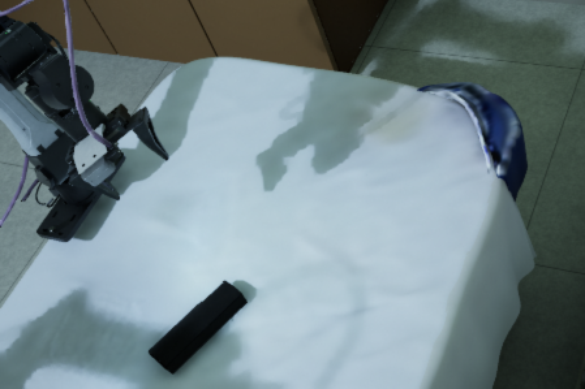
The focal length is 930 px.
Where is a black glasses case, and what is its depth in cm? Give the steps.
Pixel: (172, 361)
Opposite edges: (159, 364), (237, 289)
Size in the image = sqrt((237 - 159)**2 + (364 - 289)**2) = 108 px
Physical size ~ 16.1 cm
Distance = focal length * physical size / size in the image = 930 * 16.1 / 108 = 138.6 cm
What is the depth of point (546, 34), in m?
2.504
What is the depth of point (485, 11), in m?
2.615
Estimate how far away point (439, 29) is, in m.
2.604
